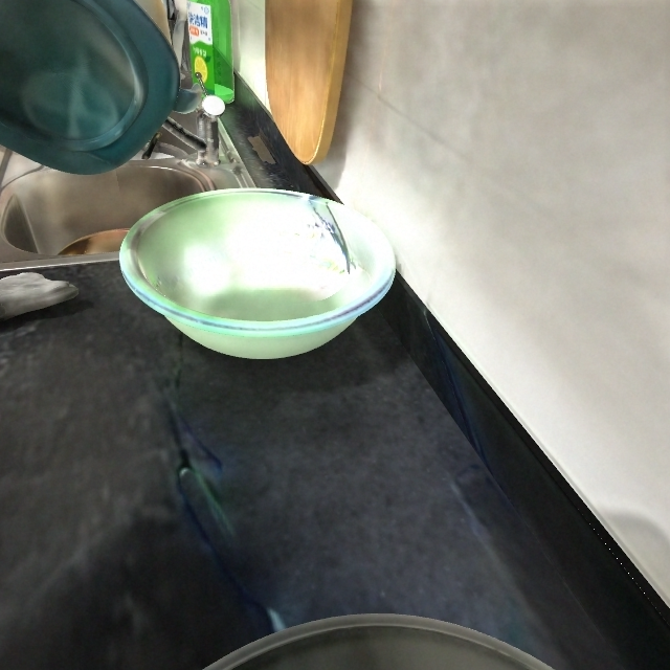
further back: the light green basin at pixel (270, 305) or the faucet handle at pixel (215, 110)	faucet handle
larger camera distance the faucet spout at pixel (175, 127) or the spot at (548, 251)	faucet spout at pixel (175, 127)
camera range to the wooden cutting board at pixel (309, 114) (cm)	60.1
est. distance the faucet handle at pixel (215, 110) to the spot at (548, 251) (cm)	65.6
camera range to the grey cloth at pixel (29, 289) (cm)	47.7
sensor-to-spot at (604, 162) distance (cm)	27.3
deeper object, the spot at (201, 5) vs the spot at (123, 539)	spot at (201, 5)
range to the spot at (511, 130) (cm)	33.6
